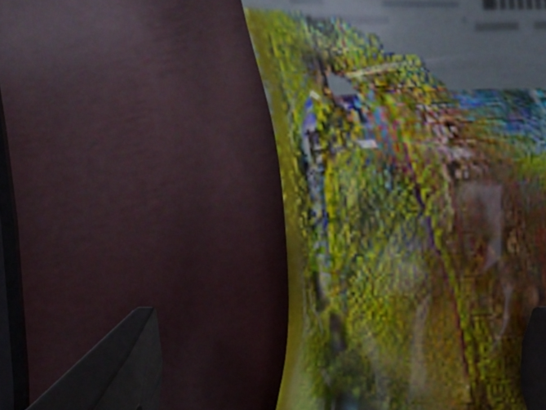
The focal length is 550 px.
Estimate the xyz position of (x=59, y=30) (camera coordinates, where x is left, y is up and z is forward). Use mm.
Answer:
(43, 35, 110)

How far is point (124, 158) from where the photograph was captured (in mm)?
110

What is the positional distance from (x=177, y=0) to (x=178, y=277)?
0.06 m

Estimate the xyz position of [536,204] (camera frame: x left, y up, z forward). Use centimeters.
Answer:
(-4.4, 0.0, 9.2)

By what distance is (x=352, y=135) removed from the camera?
91mm

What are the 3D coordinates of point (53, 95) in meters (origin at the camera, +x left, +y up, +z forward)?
(0.044, 0.022, 0.110)

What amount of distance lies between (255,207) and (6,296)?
0.171ft

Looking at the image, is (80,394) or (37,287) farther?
(37,287)

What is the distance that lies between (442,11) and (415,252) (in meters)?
0.04

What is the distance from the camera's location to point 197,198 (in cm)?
11.0

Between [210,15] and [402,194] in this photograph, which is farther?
[210,15]

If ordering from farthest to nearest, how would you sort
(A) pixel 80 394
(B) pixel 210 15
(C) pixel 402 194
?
(B) pixel 210 15 > (C) pixel 402 194 > (A) pixel 80 394

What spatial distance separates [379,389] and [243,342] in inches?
1.14

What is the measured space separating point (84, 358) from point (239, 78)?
63mm

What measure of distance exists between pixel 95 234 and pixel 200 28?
4.7cm

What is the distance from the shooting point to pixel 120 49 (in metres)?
0.11

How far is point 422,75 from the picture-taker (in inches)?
3.88

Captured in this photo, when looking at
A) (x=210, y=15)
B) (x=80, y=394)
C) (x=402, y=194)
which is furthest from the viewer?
(x=210, y=15)

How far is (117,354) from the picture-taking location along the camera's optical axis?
2.74 inches

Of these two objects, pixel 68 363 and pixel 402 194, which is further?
pixel 68 363

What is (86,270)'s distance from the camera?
0.11 metres

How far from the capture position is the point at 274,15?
0.09m

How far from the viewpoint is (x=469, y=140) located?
0.09 metres
